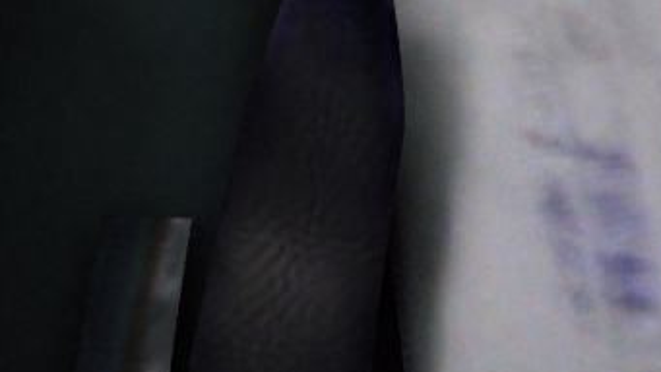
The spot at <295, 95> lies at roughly 0.13 meters from the camera.
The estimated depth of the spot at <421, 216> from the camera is 0.13 meters.
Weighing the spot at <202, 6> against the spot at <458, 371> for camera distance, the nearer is the spot at <458, 371>.
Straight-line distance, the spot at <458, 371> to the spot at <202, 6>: 0.07 meters.
